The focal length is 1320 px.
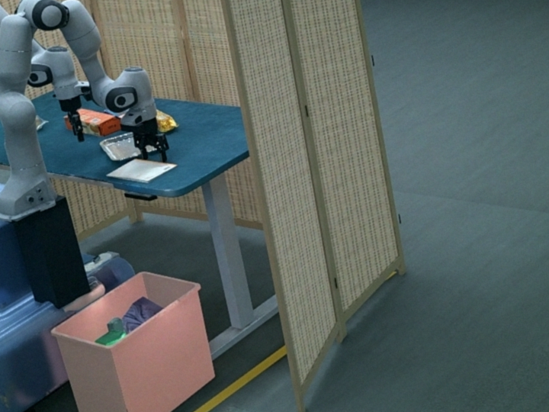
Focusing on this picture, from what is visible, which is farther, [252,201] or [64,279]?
[252,201]

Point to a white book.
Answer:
(155, 171)

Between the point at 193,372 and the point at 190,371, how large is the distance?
0.02m

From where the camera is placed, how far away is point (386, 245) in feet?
16.34

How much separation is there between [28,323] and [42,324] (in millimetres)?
49

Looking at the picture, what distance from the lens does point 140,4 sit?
5537 mm

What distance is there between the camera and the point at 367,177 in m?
4.82

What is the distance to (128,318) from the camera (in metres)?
4.54

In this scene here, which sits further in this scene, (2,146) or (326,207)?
(2,146)

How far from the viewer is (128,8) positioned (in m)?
5.59

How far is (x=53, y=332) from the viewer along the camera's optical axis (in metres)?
4.37

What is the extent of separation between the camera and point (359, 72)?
4731 millimetres

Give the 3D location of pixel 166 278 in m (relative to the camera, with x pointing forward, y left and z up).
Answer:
(4.601, 0.377, -0.252)

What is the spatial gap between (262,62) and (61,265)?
991 millimetres

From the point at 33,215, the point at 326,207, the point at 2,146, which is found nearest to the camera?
the point at 33,215

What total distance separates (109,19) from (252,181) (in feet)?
3.11

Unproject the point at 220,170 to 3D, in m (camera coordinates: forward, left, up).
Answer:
(4.409, 0.180, 0.119)

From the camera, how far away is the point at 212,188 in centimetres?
464.1
